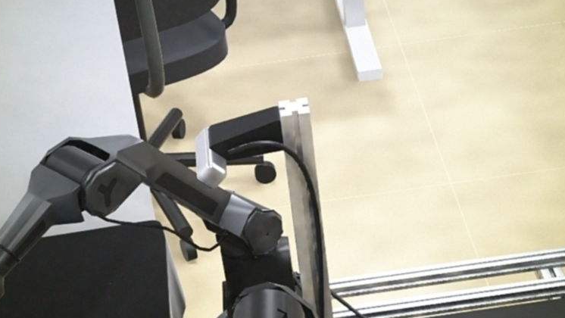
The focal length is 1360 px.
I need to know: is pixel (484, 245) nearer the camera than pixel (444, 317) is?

nope

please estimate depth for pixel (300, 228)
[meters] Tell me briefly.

From the lens, pixel (300, 228) is about 1.41 m away.

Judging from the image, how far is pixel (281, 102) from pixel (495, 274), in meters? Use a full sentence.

A straight line from pixel (281, 102) to pixel (495, 274) would be 0.64 m long.

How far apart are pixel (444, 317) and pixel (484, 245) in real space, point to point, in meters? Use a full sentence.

The actual distance between pixel (444, 317) and pixel (484, 245) is close to 1.39 m.

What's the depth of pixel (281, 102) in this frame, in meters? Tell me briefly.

The camera is separated from pixel (281, 102) by 1.36 m.

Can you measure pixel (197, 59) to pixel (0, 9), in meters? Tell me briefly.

From pixel (197, 59) to pixel (0, 9) it is 1.22 m.

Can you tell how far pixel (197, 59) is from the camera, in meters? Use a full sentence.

The distance from the camera to pixel (197, 59) comes out to 3.13 m.

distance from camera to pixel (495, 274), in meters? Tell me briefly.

In camera coordinates, pixel (495, 274) has a depth of 1.89 m.

